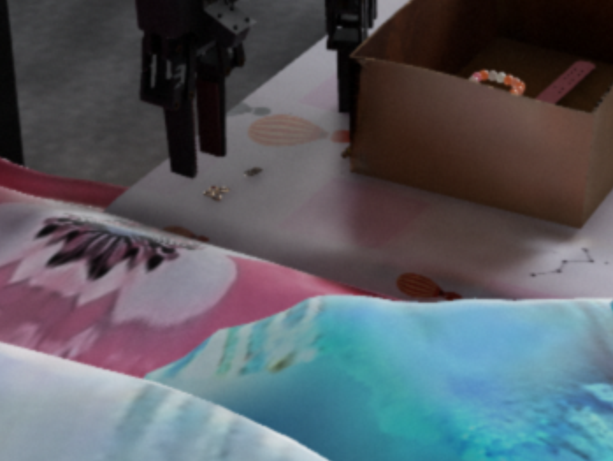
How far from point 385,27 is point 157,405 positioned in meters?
0.78

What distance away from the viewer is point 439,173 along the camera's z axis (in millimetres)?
1681

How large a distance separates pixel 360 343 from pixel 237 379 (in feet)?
0.30

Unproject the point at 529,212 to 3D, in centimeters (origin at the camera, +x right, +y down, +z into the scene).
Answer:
(18.8, -1.5, 165.4)

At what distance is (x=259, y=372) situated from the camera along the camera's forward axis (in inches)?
46.53

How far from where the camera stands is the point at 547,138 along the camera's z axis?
1.61m

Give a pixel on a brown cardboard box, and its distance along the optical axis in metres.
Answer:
(568, 0), 1.882 metres

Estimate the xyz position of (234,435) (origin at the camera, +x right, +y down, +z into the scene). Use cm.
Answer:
(-3.5, 10.0, 97.3)

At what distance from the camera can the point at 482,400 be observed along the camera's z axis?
1060 mm

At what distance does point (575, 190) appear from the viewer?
162.0 cm

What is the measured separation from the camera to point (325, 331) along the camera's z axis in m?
1.17

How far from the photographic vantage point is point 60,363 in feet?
3.43

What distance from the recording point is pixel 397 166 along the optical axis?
1.70m

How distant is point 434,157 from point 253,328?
48.5 cm
